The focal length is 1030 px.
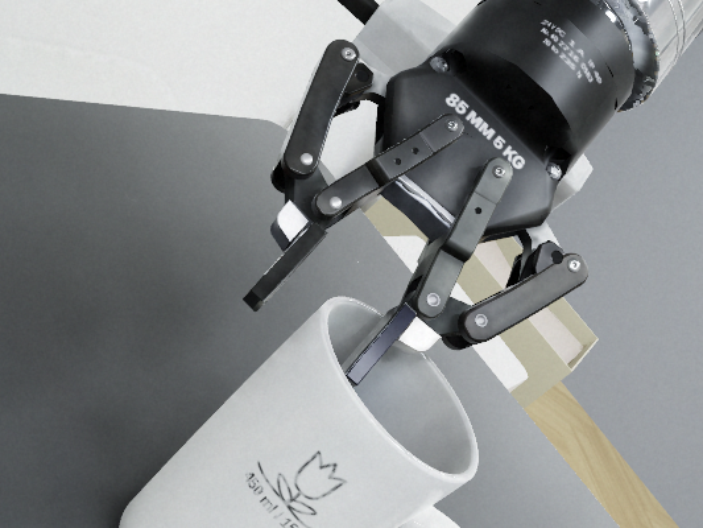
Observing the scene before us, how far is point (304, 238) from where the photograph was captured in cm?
38.3

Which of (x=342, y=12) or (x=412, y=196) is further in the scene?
(x=342, y=12)

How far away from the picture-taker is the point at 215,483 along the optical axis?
0.379m

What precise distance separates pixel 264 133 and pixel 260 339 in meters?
0.306

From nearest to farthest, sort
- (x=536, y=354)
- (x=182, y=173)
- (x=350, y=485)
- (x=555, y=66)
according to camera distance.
(x=350, y=485)
(x=555, y=66)
(x=182, y=173)
(x=536, y=354)

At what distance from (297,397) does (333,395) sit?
0.051 feet

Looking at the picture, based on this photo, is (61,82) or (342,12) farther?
(342,12)

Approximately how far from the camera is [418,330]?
1.278 ft

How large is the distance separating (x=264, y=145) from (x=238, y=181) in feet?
0.345

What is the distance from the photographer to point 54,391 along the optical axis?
44.4cm

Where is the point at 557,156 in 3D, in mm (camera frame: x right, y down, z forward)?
(83, -44, 417)

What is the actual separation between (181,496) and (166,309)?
0.614ft

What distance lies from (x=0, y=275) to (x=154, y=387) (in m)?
0.091

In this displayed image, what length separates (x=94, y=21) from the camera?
134.3 cm

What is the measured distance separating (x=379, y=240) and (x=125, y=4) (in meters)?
0.632

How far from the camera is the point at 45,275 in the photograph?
19.58 inches

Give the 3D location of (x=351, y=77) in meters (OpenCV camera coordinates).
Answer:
(0.000, -0.072, 0.399)

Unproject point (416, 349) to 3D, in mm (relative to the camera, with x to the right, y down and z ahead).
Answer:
(24, 32, 388)

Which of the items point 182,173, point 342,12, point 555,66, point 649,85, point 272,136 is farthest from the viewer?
point 342,12

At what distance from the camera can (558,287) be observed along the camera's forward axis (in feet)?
1.323

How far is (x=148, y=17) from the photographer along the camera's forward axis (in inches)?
55.90

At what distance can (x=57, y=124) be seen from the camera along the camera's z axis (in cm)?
61.1

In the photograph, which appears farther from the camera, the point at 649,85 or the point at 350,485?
the point at 649,85
